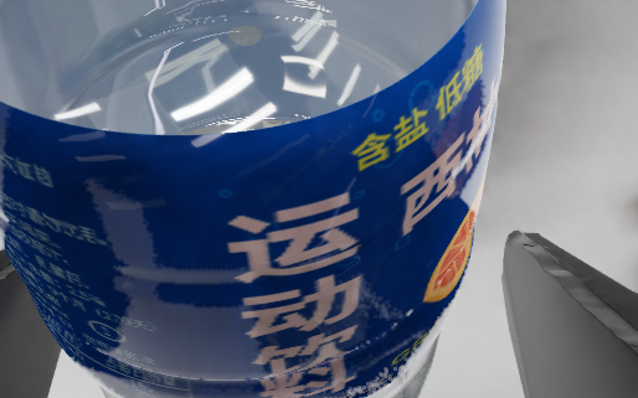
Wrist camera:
Let me know the depth of the spot at (174, 194). Use cm. Round it.
Answer:
6
If I'm looking through this camera, how far away is the spot at (366, 107)? Use cm. Round it.
Answer:
6
What's the camera's distance to the spot at (492, 115)? Use cm. Round it.
Answer:
9
Tell me the distance between the camera and the spot at (463, 26). Use cm. Round it.
Answer:
7
Which is the more faraway one, the spot at (188, 384) or the spot at (142, 184)?
Answer:
spot at (188, 384)
Check whether the distance from the camera to the spot at (49, 295) is below 4 centimeters. Return a boolean.
Answer:
False
